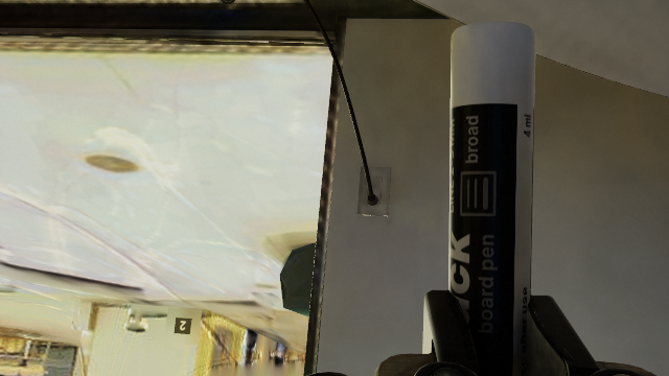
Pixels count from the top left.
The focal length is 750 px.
the point at <321, 9> range from camera: 1.8 meters
the point at <428, 159> observed depth: 1.7 meters
camera range to the point at <195, 49>: 1.9 meters
range to the point at <592, 242>: 1.6 meters
the point at <330, 361> distance from viewpoint: 1.6 meters
the marker at <491, 119> or the point at <46, 10> nearer camera: the marker at <491, 119>
